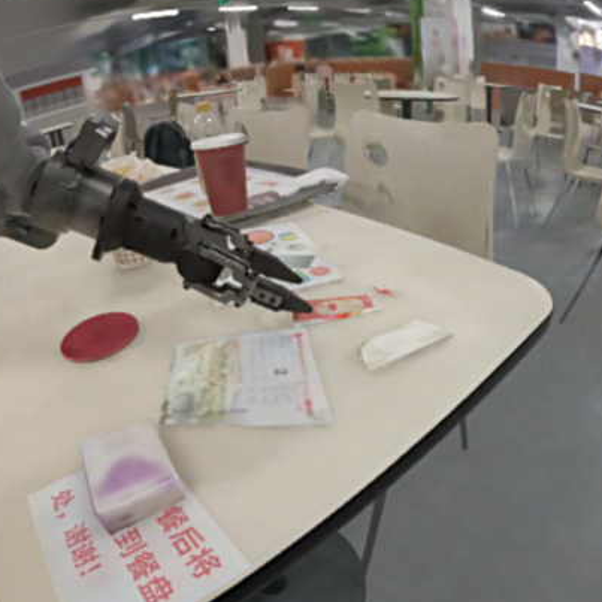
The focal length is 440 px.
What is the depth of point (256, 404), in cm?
33.1
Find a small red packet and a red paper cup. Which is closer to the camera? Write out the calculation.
Small red packet: pixel (342, 305), depth ~ 43.0 cm
Red paper cup: pixel (212, 163), depth ~ 64.0 cm
Compare the depths: 43.0 < 64.0
Closer: small red packet
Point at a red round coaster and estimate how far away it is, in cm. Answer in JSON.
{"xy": [112, 332], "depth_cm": 44.2}
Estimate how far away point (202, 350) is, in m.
0.393
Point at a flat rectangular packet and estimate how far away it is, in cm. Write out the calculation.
Location: (241, 387)
Endpoints: (167, 376), (319, 376)
Size in the image = 319 - 167 = 152 px
True size ~ 12.8 cm
Distance = focal length * true size / size in the image = 440 * 12.8 / 152 = 37.1 cm
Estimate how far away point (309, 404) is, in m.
0.324
